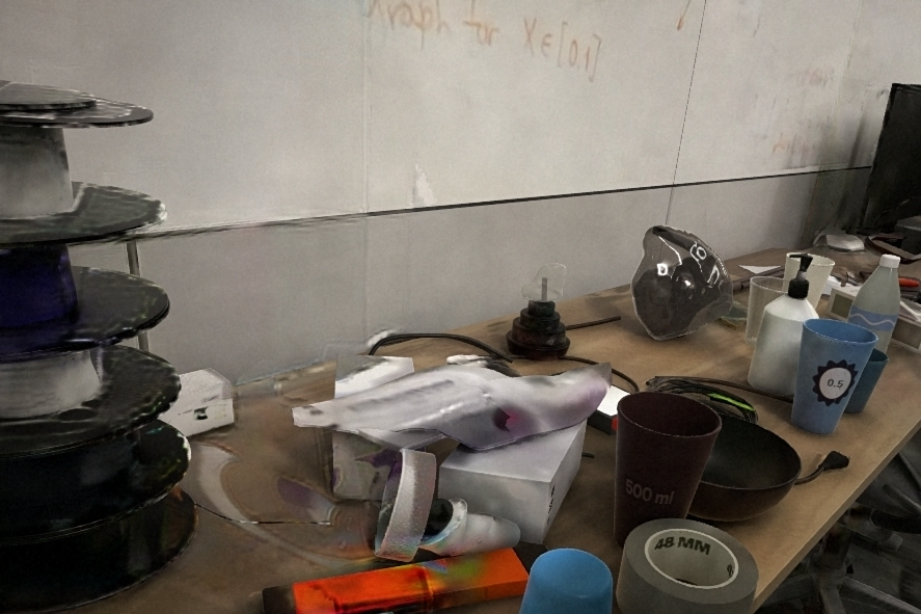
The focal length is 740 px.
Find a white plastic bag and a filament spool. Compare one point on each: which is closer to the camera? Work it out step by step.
White plastic bag: pixel (485, 402), depth ~ 73.8 cm
Filament spool: pixel (82, 569), depth ~ 57.6 cm
Comparison: 57.6 < 73.8
Closer to the camera: filament spool
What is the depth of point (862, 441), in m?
0.950
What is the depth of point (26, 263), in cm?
47.7
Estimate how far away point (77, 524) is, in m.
0.514
